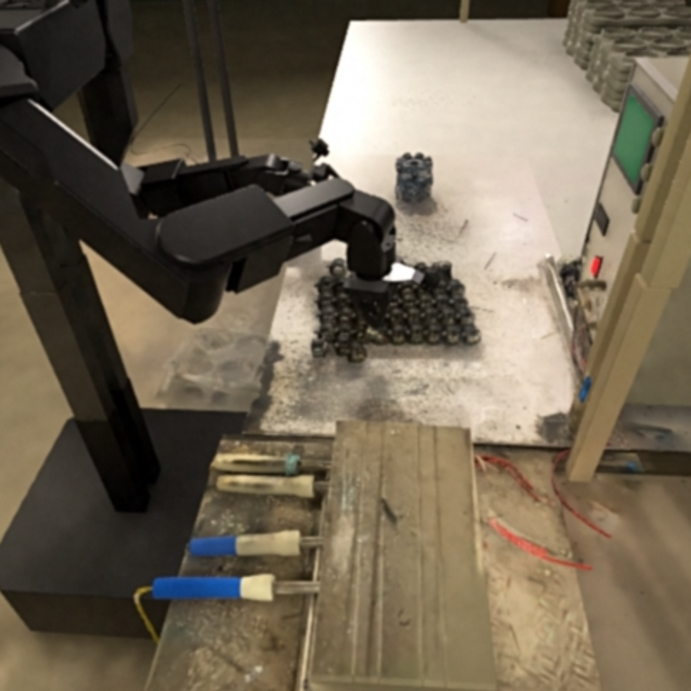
> Depth reading at the teal collared soldering iron at [254, 462]? No need to be exact.
32 inches
> How far from the camera would you say the surface at [118, 235] is? No need to be exact.
27 inches
> how far away is the surface at [261, 590] from the camera in this shot
No need to be exact.
27 inches
> Can you tell how far the surface at [668, 542] is from the camera? No need to be exact.
31 inches
> How far is the surface at [674, 275] from where the picture was taken? No need to be exact.
24 inches
